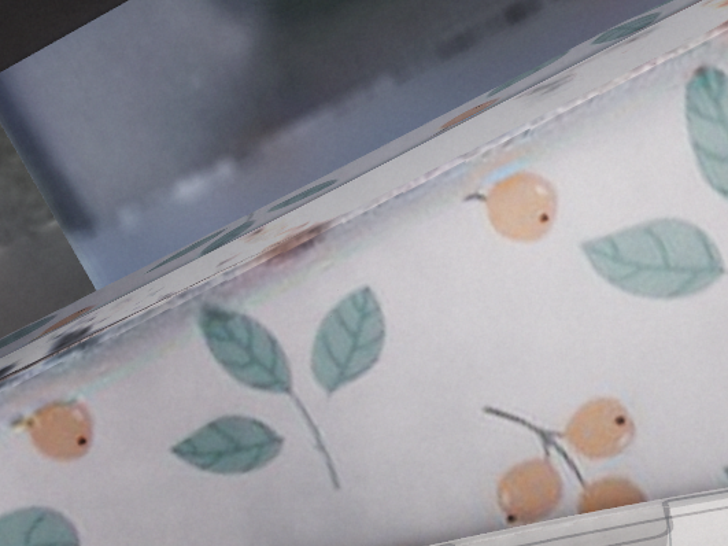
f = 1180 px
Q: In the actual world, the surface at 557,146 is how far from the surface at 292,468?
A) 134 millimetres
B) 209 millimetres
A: A) 134 millimetres
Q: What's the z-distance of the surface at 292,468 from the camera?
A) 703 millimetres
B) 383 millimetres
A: B) 383 millimetres
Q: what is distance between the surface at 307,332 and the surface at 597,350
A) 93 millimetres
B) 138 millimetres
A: A) 93 millimetres
